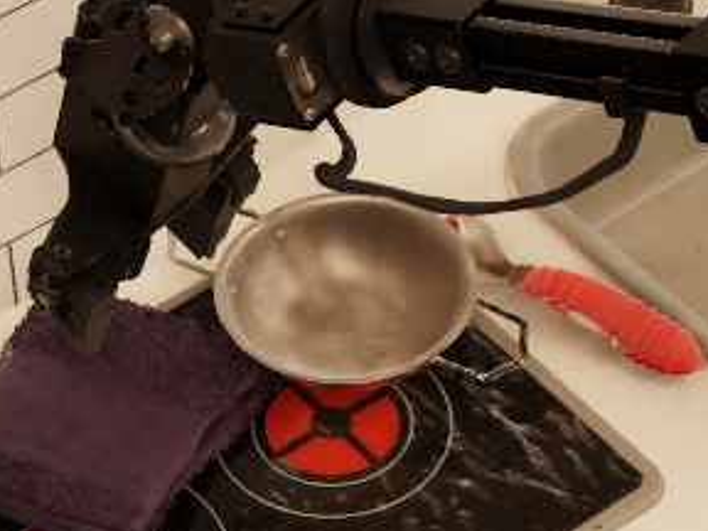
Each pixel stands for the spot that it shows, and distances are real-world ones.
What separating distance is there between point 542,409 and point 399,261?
0.09m

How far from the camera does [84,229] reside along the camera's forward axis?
1.02 metres

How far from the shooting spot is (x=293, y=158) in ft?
4.22

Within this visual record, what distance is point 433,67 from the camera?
2.874ft

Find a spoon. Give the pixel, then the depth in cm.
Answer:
(569, 286), 121.1 cm

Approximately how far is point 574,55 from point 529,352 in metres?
0.38

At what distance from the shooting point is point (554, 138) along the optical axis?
4.246ft

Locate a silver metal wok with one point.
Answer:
(397, 279)

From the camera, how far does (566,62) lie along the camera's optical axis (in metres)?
0.85

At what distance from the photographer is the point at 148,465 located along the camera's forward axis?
114.1cm

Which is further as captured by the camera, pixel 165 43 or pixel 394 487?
pixel 394 487

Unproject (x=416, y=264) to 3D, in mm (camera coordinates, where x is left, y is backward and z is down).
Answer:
(-25, -1222, 0)

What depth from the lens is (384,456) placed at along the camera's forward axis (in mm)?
1170

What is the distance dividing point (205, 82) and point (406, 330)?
269 millimetres

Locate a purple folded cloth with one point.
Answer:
[138,446]

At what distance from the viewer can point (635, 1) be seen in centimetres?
132.5

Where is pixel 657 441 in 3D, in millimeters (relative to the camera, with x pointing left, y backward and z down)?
(-115, -1179, 67)

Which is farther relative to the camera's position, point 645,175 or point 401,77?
point 645,175

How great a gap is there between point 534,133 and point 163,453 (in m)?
0.24

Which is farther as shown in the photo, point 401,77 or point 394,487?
point 394,487
